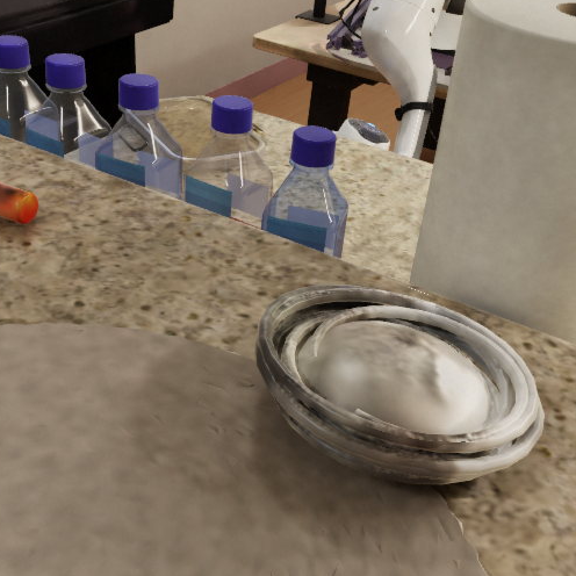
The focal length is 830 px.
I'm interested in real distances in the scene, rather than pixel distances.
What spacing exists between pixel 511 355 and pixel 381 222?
1.474 feet

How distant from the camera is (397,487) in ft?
1.25

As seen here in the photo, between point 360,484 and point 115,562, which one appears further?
point 360,484

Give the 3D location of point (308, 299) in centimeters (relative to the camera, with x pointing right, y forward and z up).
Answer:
(1.1, 44.9, -0.6)

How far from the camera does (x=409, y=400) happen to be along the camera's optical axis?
38.6 centimetres

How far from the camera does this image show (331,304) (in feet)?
1.54

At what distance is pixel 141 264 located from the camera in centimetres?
53.2

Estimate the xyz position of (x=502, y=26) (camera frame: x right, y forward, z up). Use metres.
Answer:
(0.117, 0.463, 0.143)

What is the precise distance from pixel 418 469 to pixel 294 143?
0.950 ft

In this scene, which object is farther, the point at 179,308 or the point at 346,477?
the point at 179,308

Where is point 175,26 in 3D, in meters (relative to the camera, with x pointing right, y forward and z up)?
(-0.396, 2.968, 0.923)

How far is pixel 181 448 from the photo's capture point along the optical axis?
0.39m

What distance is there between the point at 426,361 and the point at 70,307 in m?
0.21

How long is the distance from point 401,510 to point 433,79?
1058 millimetres

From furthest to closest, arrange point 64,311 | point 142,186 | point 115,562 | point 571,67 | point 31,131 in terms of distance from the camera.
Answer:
1. point 31,131
2. point 142,186
3. point 64,311
4. point 571,67
5. point 115,562

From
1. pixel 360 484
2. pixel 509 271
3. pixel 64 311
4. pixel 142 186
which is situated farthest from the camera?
pixel 142 186

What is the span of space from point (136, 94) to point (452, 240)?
0.27 metres

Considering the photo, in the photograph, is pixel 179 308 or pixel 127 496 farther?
pixel 179 308

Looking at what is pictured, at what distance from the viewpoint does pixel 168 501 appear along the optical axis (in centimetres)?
36.0

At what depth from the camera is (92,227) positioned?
567 millimetres

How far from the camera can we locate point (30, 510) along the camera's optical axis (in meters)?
0.35

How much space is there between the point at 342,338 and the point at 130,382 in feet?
0.36

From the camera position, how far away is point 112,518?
34.9 cm
